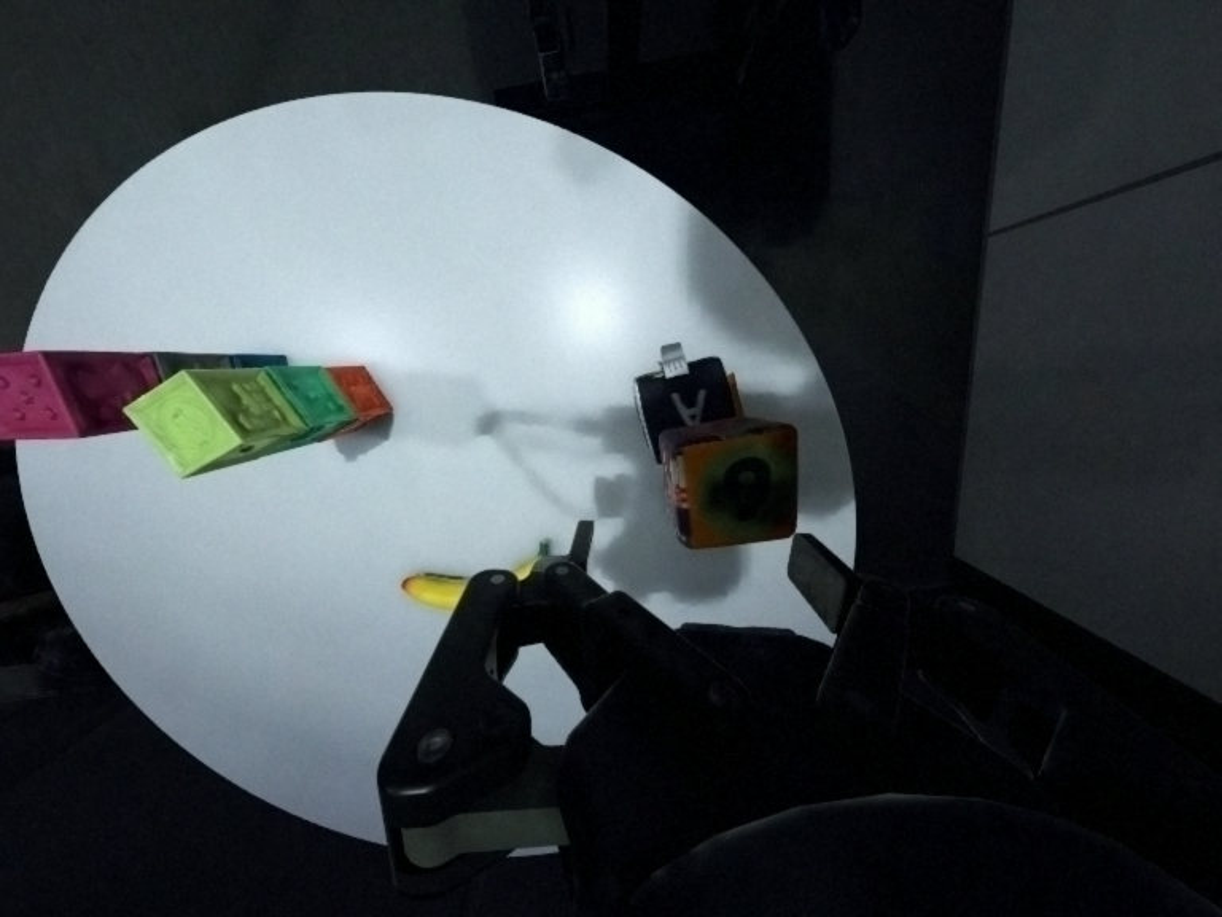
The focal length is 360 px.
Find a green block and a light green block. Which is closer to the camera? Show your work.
Green block: at (319, 413), depth ~ 29.6 cm
Light green block: at (217, 417), depth ~ 22.6 cm
Compare the depths: 22.6 < 29.6
Answer: light green block
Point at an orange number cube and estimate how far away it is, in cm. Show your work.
Position in the image: (751, 497)
Opposite edges: (666, 490), (798, 473)
Span in the image = sqrt((798 - 666)**2 + (490 - 473)**2) = 133 px
True span ~ 8.7 cm
Depth = focal length * true span / span in the image = 360 * 8.7 / 133 = 23.5 cm
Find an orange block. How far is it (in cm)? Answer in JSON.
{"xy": [369, 411], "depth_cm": 35.0}
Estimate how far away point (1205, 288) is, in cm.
62.5
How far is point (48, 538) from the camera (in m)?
0.430
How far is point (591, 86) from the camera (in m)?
0.806
